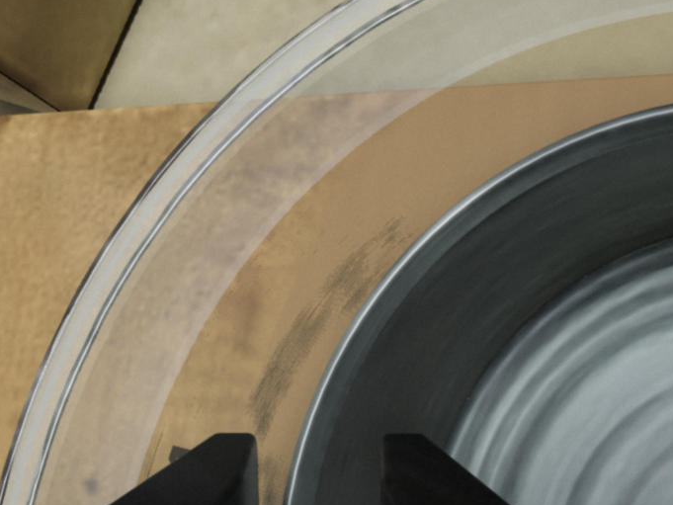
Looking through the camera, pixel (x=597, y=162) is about 12.3cm away.
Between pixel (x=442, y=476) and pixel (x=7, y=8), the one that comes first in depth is pixel (x=442, y=476).
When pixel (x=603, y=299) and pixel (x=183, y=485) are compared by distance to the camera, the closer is pixel (x=183, y=485).
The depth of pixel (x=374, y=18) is 10.2cm.
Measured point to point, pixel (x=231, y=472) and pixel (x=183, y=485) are 0.5cm apart.
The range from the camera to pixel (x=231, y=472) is 10.5cm.
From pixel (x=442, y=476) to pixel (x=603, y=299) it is 5.1cm.
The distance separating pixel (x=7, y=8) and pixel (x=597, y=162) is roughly 11.3cm.
